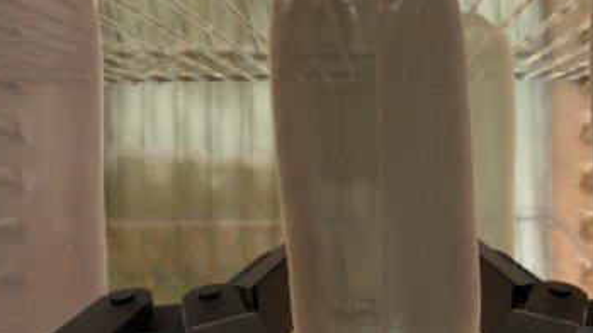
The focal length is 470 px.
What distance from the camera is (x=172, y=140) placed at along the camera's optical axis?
1.644 ft

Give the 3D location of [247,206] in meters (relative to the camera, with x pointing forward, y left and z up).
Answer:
(0.489, 0.045, -0.040)

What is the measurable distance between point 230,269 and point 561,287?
424mm

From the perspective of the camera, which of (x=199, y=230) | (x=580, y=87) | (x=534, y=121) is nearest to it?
(x=580, y=87)

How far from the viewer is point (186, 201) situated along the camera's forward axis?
1.644 feet

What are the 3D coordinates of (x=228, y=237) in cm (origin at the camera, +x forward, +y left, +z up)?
(49.4, 6.4, -7.1)

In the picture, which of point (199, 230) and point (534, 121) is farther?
point (199, 230)

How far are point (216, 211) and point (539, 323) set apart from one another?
43.4 cm

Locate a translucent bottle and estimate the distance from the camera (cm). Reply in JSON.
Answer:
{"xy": [413, 248], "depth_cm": 10.1}

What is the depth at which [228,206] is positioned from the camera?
0.493 meters

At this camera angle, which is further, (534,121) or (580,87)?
(534,121)

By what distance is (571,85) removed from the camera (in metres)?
0.383

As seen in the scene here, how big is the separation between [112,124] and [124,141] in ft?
0.068

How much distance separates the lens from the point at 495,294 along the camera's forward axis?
0.373 feet

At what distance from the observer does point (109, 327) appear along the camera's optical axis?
0.342 ft

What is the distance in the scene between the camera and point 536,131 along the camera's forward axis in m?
0.431

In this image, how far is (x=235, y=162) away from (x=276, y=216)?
0.068 metres

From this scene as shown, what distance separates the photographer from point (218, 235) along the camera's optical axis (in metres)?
0.496
